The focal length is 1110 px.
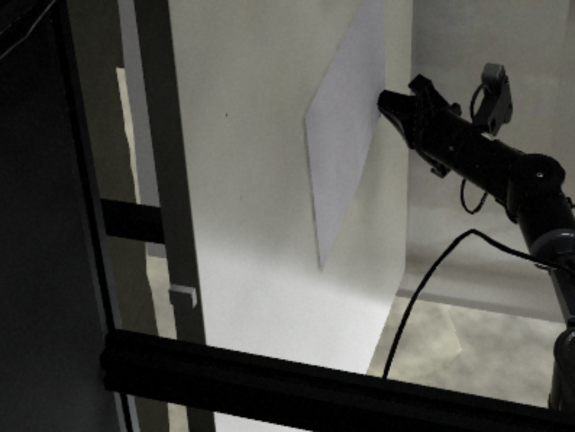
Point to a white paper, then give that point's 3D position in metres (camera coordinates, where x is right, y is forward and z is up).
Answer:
(349, 131), at (0.068, 1.204, 0.092)

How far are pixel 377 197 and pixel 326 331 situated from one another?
235 mm

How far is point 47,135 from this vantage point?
0.627 metres

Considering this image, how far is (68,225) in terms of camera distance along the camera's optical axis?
0.668m

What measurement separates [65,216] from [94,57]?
5.365ft

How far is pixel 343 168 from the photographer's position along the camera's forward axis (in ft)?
3.954

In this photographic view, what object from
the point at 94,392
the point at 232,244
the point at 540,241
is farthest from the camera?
the point at 540,241

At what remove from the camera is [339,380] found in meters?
0.707

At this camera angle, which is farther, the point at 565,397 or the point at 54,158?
the point at 565,397

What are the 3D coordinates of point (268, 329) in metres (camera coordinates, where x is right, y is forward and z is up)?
(-0.017, 1.029, -0.105)

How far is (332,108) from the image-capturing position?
44.37 inches

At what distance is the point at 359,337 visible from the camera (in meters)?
1.435

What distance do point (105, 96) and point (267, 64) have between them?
1.451 meters

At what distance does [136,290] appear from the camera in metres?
2.618

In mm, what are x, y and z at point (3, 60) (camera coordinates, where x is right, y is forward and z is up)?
(-146, 573, 80)

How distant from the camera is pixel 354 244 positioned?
52.16 inches

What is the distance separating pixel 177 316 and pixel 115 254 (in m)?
1.640

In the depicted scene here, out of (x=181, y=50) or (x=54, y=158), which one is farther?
(x=181, y=50)
